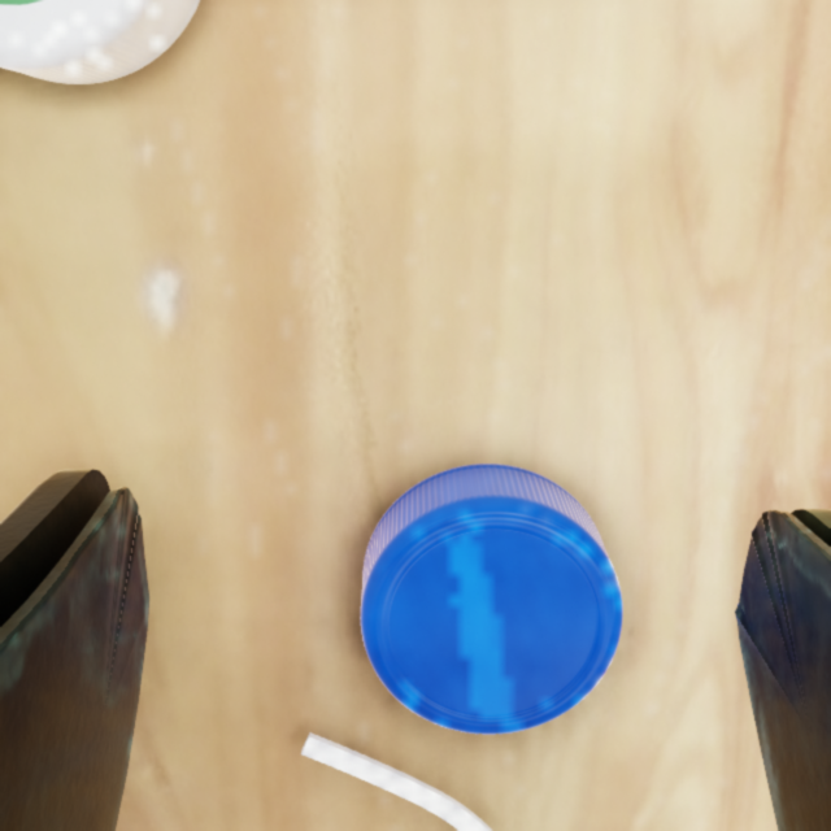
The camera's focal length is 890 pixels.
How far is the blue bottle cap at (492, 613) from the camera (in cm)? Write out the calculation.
True size ≈ 3.1 cm
Endpoints: (492, 463), (492, 734)
Size in the image = 734 - 463 = 271 px
Distance from the camera = focal length · true size / size in the image = 890 · 3.1 / 271 = 10.2 cm
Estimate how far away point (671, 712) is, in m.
0.12
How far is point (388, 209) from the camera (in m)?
0.10
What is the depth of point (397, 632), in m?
0.10
